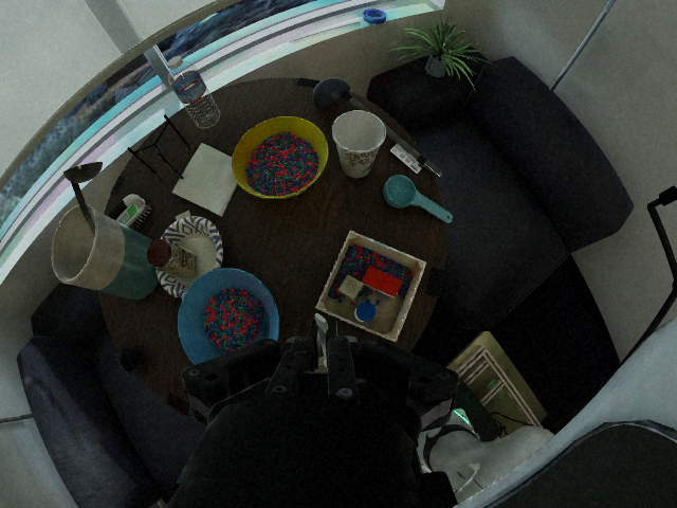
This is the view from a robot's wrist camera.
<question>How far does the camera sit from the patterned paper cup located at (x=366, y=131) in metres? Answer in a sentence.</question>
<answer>That's 0.493 m.</answer>
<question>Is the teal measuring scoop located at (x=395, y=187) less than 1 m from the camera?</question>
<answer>Yes.</answer>
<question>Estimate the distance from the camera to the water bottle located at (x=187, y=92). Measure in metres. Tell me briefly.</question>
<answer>Approximately 0.462 m.</answer>
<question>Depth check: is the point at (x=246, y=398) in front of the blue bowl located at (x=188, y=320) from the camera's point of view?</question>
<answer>Yes.</answer>
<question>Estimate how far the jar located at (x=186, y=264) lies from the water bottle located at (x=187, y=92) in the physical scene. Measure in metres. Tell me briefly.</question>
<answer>Approximately 0.334 m.</answer>
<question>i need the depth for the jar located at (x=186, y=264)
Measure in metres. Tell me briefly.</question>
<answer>0.464 m or so.</answer>
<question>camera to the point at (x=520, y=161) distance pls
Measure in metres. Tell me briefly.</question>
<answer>Maybe 1.162 m.</answer>
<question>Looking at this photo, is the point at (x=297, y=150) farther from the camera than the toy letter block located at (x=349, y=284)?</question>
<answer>Yes.</answer>
